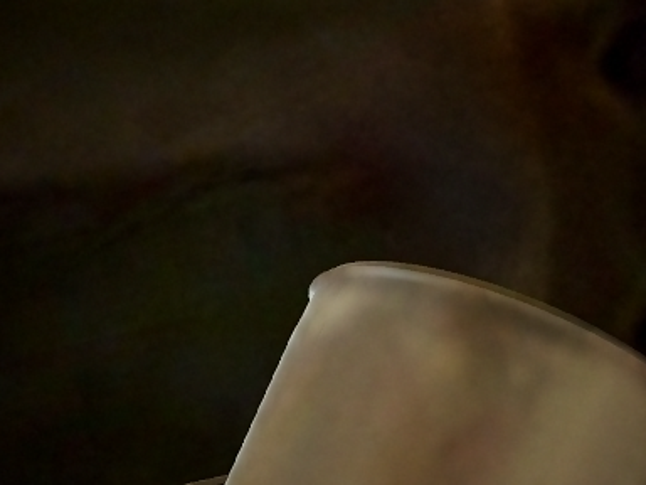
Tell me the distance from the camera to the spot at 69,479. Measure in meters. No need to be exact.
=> Approximately 1.9 m.
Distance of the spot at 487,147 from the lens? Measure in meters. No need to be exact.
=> The camera is 1.9 m from the spot at 487,147.
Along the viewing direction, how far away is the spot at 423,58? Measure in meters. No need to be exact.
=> I'd estimate 1.9 m.
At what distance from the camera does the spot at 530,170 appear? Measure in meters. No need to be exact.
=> I'd estimate 1.9 m.
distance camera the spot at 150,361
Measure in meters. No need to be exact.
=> That's 1.9 m.
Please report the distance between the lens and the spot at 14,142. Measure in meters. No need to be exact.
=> Its depth is about 1.9 m.
